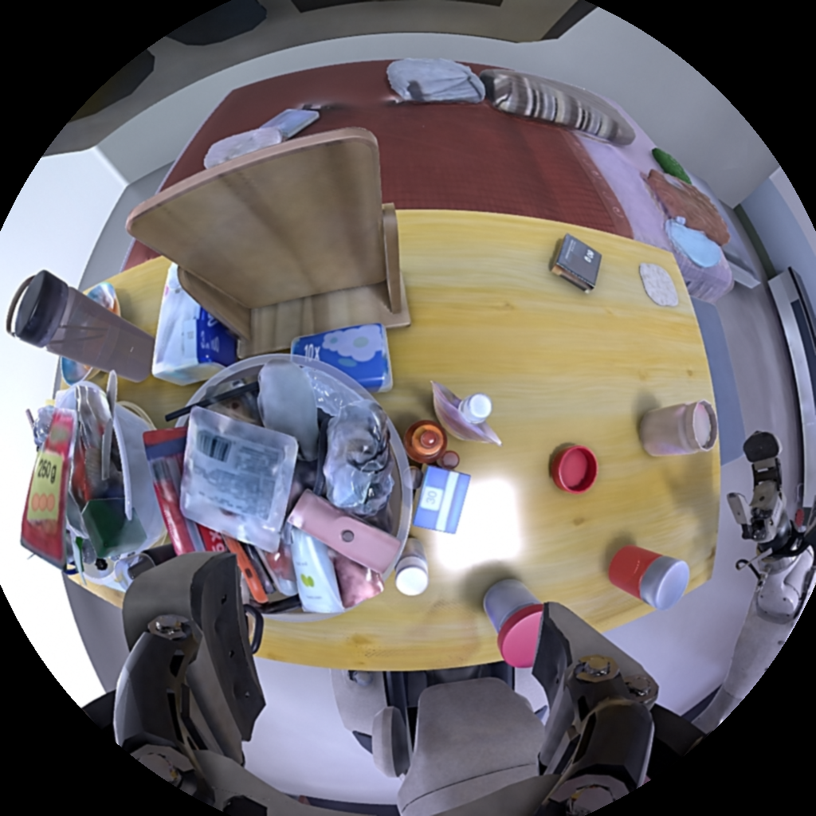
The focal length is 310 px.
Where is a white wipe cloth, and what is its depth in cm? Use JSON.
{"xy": [655, 285], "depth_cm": 35.2}
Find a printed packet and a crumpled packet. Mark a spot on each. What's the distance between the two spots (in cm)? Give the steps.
Printed packet: pixel (246, 479), depth ~ 20.7 cm
Crumpled packet: pixel (361, 457), depth ~ 20.8 cm
Offset across the image ~ 9.3 cm
Depth offset = 20.8 - 20.7 = 0.1 cm
Distance = sqrt(offset across the image**2 + depth offset**2) = sqrt(9.3**2 + 0.1**2) = 9.3 cm
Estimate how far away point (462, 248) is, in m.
0.355
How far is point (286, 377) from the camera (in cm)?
23.4
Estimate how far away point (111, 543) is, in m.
0.151
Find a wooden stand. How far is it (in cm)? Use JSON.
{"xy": [253, 253], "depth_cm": 20.5}
